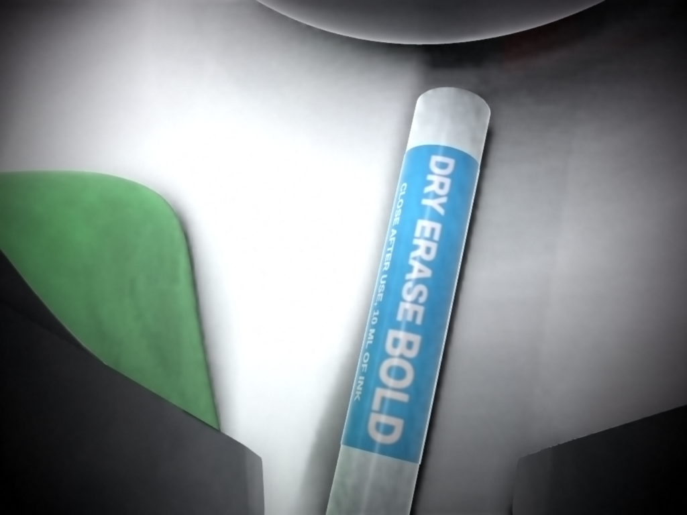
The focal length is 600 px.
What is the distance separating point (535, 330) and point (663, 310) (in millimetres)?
25

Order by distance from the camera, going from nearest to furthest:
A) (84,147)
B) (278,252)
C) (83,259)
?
(83,259)
(278,252)
(84,147)

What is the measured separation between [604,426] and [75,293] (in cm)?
10.1

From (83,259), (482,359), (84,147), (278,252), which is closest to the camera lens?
(83,259)

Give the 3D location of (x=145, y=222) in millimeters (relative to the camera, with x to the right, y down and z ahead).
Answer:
(-44, -8, 133)

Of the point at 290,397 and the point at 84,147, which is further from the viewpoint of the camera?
the point at 84,147

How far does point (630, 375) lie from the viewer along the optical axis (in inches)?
4.67

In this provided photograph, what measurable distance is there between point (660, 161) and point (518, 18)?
0.154 ft

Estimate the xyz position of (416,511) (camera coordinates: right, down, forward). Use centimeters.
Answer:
(1.5, 5.1, 12.0)

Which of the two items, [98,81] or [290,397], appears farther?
[98,81]

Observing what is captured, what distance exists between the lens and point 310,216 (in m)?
0.148

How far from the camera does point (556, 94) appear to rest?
0.468 feet

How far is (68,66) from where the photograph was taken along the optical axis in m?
0.186

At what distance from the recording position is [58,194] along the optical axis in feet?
0.360

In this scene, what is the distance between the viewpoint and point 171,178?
0.531ft

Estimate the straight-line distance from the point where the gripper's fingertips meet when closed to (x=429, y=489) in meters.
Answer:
0.024

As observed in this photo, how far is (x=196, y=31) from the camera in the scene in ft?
0.583

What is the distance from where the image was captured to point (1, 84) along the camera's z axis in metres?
0.191

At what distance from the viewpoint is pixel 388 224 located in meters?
0.142

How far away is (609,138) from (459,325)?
0.055 meters

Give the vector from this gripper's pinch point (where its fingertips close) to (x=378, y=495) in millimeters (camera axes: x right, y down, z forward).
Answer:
(-1, 4, 6)

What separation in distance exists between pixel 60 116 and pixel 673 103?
165 millimetres

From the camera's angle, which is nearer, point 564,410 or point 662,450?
point 662,450

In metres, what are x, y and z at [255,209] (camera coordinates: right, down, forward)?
(-0.022, -0.012, 0.152)

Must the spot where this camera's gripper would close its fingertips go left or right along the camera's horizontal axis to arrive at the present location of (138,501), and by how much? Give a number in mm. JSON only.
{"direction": "left", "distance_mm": 23}

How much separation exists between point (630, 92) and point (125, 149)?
0.132 metres

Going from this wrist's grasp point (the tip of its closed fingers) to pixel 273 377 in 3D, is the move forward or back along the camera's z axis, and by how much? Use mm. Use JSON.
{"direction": "forward", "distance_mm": 36}
